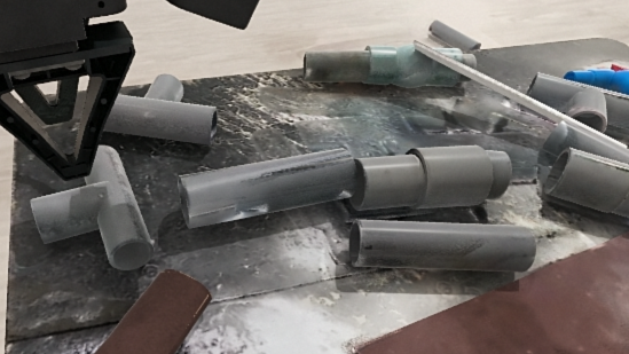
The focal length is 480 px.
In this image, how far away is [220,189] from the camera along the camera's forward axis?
27.2 cm

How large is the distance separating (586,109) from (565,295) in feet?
0.565

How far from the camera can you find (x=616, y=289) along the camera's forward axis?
0.297 m

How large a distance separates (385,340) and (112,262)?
14.9cm

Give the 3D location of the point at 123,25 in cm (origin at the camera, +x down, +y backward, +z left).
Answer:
(-6.0, -19.3, 7.8)

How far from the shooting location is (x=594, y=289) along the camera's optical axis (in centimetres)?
29.4

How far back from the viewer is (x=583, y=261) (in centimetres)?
31.1

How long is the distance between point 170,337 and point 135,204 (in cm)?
9.0

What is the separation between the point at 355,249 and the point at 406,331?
0.058 metres

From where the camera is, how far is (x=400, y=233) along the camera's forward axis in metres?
0.271

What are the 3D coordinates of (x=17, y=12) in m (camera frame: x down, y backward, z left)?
(-0.054, -0.151, 0.097)

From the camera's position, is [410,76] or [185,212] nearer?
[185,212]

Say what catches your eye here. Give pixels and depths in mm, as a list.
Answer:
- rolled brown sandpaper [167, 309]: 217 mm
- blue valve fitting [590, 183]: 333 mm
- grey pipe tee [124, 252]: 259 mm
- grey coupling [406, 187]: 303 mm

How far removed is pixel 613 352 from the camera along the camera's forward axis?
10.32 inches

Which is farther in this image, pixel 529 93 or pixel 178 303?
pixel 529 93

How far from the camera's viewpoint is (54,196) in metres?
0.252

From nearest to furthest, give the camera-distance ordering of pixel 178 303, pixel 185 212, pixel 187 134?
pixel 178 303 < pixel 185 212 < pixel 187 134

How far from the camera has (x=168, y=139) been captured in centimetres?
33.9
